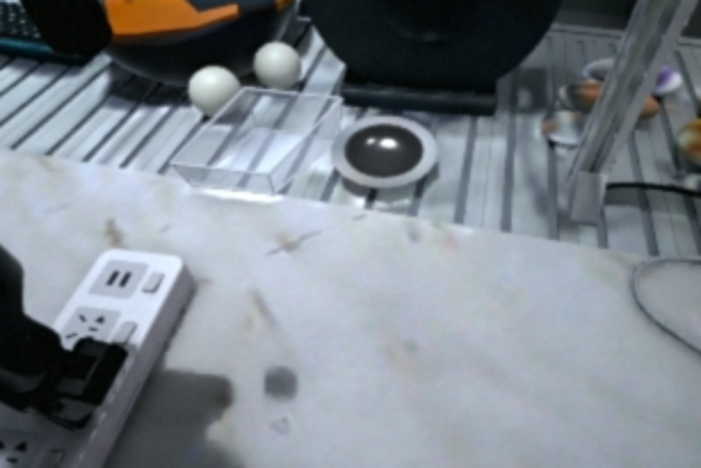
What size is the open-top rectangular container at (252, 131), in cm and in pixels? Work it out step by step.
Actual size ≈ 13.9 cm
Edge pixels: (216, 189), (311, 93)
Apparent size = √((311 - 216)² + (189 - 93)²) = 135 px
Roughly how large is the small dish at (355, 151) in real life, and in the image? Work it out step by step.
Actual size ≈ 11.0 cm
Edge pixels: (331, 152), (435, 152)
Apparent size = 435 - 331 = 104 px
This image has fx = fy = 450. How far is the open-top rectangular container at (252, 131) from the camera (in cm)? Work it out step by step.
Distance = focal length · actual size / apparent size = 450 · 13.9 / 135 = 46.3 cm
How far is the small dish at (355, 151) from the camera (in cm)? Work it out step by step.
Distance = focal length · actual size / apparent size = 450 · 11.0 / 104 = 47.6 cm
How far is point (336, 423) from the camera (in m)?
0.31
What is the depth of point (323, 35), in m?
0.49
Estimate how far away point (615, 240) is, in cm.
41.9
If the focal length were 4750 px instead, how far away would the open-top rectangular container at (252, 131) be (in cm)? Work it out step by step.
Distance = focal length · actual size / apparent size = 4750 · 13.9 / 135 = 489.1 cm
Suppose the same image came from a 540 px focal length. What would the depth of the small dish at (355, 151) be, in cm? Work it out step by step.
Distance = focal length · actual size / apparent size = 540 · 11.0 / 104 = 57.1 cm
